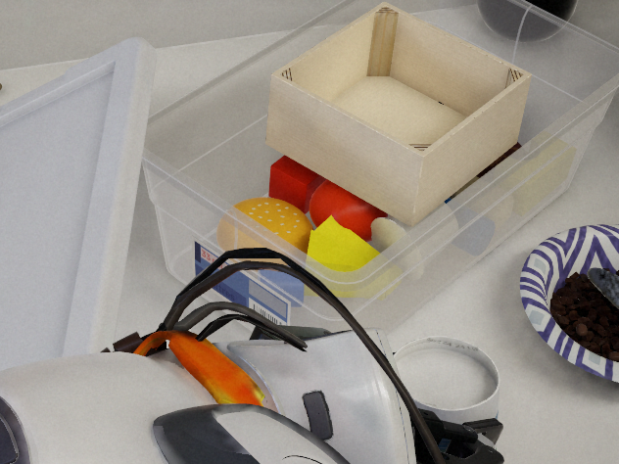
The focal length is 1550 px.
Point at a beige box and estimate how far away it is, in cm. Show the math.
Position in the image: (361, 133)
Endpoints: (302, 53), (492, 162)
Span in the image = √((492 − 302)² + (162 − 53)²) = 219 px
Physical span ≈ 15.5 cm
Depth = focal length × physical span ÷ span in the image = 1550 × 15.5 ÷ 219 = 109.7 cm
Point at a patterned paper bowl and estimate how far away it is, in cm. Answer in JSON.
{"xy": [547, 273], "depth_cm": 104.7}
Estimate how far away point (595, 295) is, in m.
1.063
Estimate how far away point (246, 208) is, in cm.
109.8
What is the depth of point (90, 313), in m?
0.875
